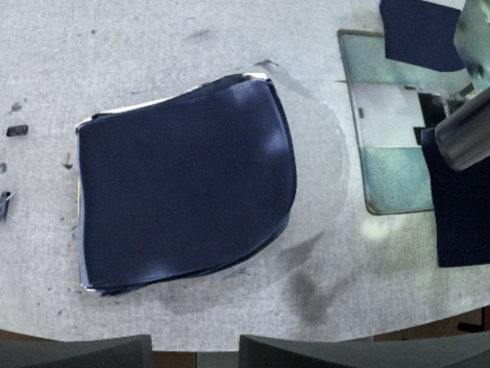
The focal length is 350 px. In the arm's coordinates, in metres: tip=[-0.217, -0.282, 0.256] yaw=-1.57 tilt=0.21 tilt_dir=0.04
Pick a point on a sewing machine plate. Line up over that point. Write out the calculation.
Sewing machine plate: at (391, 116)
Spot straight below the gripper: (198, 291)
Error right in the picture ≈ 0.182 m
Error up in the picture ≈ 0.145 m
Picture right, in the arm's axes = (cos(yaw), sin(yaw)) = (cos(-1.57), sin(-1.57)) = (0.001, -1.000)
Picture up, in the arm's axes = (-sin(yaw), cos(yaw)) = (1.000, 0.001)
Move = error right * picture right + error up * picture up = 0.182 * (0.001, -1.000) + 0.145 * (1.000, 0.001) = (0.145, -0.182) m
Goal = tip + move = (-0.217, -0.282) + (0.145, -0.182) = (-0.072, -0.464) m
Length of the move = sqrt(0.145^2 + (-0.182)^2) = 0.233 m
Lined up before the move (within 0.02 m)? 0.233 >= 0.02, so no
